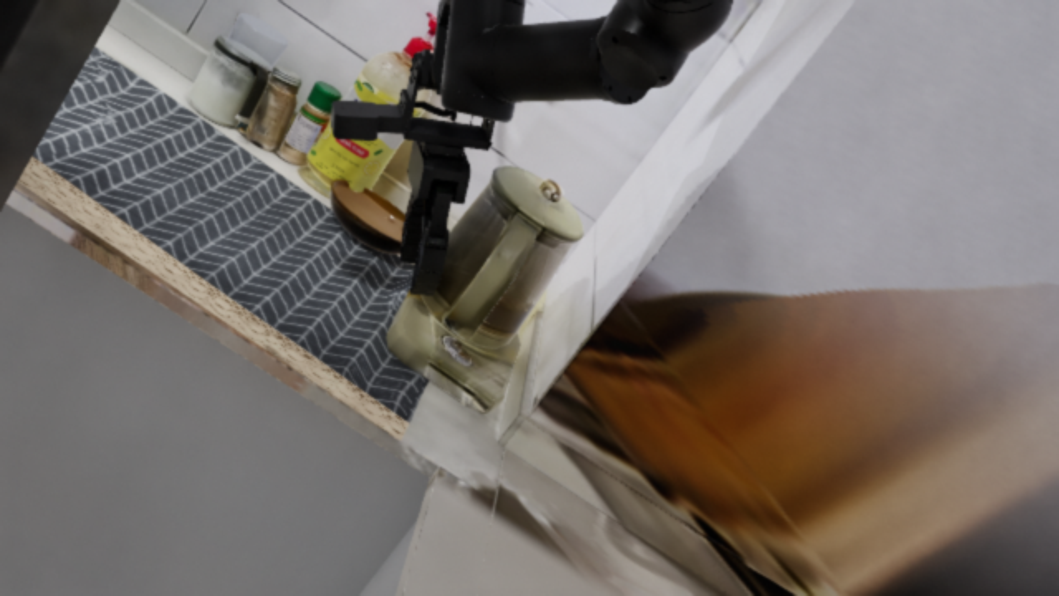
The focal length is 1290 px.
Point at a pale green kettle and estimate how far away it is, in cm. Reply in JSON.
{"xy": [517, 207], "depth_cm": 142.7}
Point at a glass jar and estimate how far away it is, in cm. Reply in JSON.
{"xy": [240, 93], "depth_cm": 164.7}
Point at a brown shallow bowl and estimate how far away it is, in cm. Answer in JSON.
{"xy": [383, 222], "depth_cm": 170.0}
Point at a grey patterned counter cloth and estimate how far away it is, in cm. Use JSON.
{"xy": [224, 199], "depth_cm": 147.5}
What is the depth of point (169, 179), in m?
1.428
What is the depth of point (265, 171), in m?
1.609
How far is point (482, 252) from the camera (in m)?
1.448
